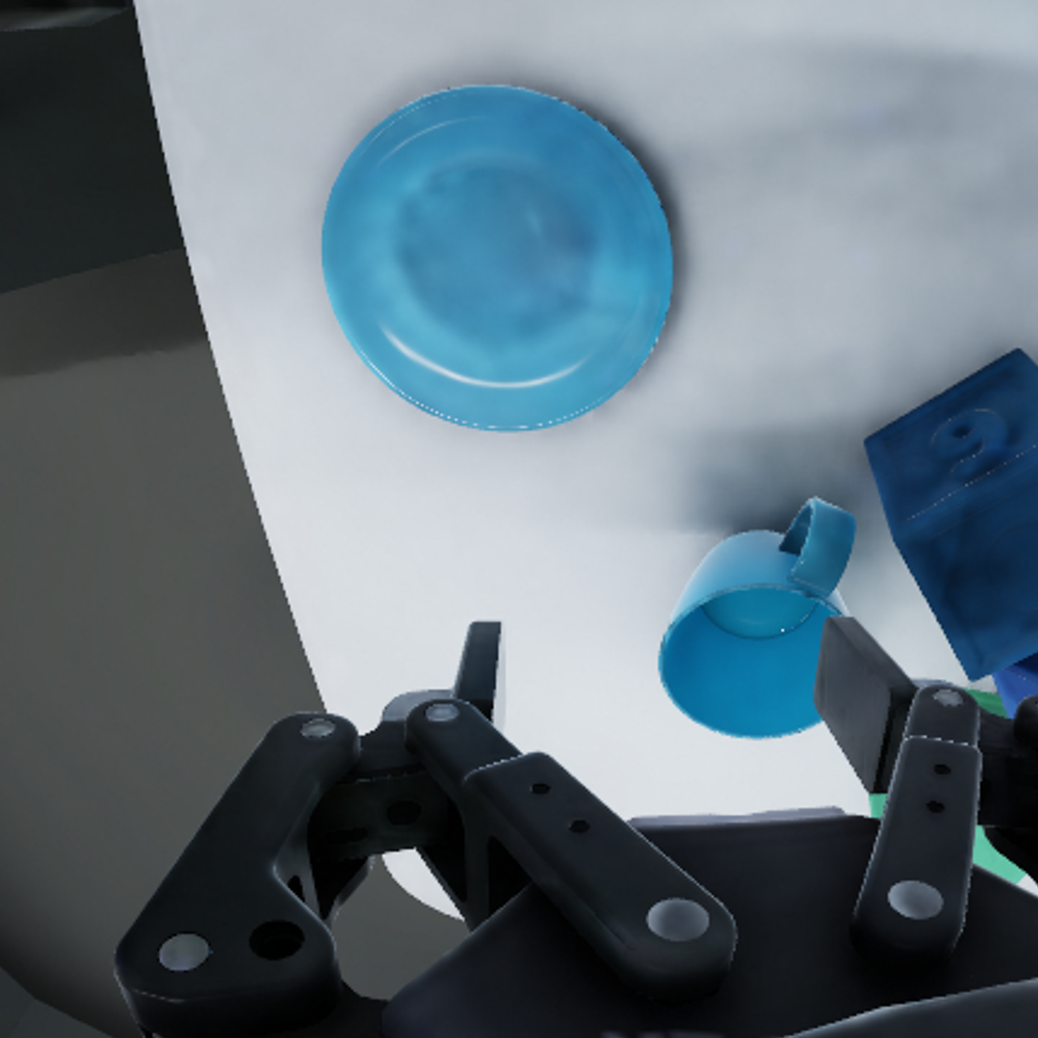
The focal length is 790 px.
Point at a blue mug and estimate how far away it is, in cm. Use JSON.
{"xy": [717, 632], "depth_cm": 25.0}
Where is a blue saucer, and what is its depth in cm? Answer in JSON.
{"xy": [465, 221], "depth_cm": 20.3}
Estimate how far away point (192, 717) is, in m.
1.676
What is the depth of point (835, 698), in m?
0.148
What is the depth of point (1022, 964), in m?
0.061
